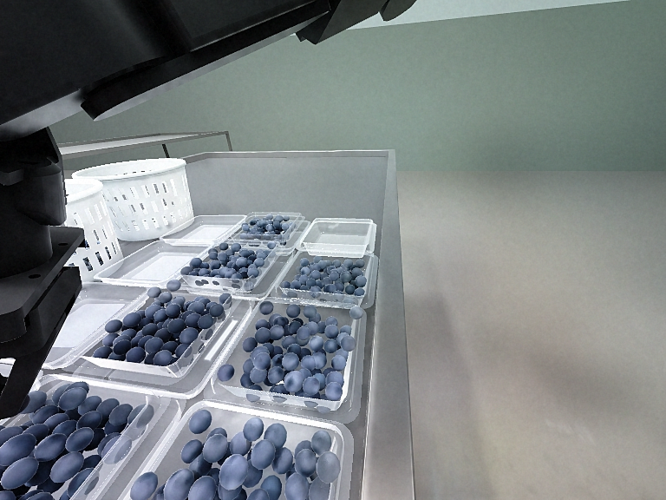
Q: Given 80 mm, is the open clamshell at [117, 456] nearer the camera than that?
A: no
Q: Between pixel [396, 214] and the blueberries at [232, 469], what's closest to the camera? Answer in a sentence.
A: Measured from the camera, the closer of pixel [396, 214] and the blueberries at [232, 469] is the blueberries at [232, 469].
Q: how far is it the blueberries at [232, 469] to the open clamshell at [117, 456]
Answer in mm. Answer in a sentence.
A: The distance of the blueberries at [232, 469] from the open clamshell at [117, 456] is about 79 mm.
Q: Say which is more distant from the camera: pixel [308, 187] or pixel [587, 392]. Answer in a sentence.
A: Of the pair pixel [308, 187] and pixel [587, 392], the one farther out is pixel [587, 392].
